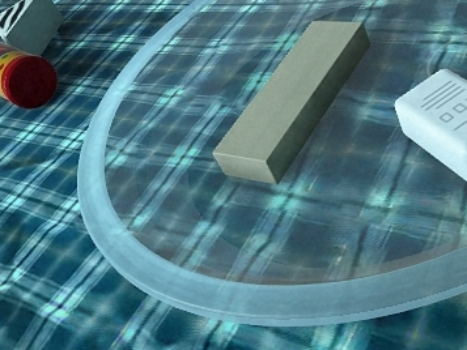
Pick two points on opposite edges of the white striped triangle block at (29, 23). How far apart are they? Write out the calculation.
Real size ≈ 3.4 cm
Edge pixels: (16, 3), (45, 47)
Apparent size = √((45 − 16)² + (47 − 3)²) = 53 px
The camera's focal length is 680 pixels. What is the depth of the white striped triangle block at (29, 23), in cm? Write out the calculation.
Depth = focal length × real size ÷ apparent size = 680 × 3.4 ÷ 53 = 43.6 cm
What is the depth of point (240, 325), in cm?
22.5
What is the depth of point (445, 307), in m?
0.20
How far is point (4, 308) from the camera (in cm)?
27.1
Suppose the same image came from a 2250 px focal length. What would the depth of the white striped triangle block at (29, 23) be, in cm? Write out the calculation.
Depth = focal length × real size ÷ apparent size = 2250 × 3.4 ÷ 53 = 144.3 cm
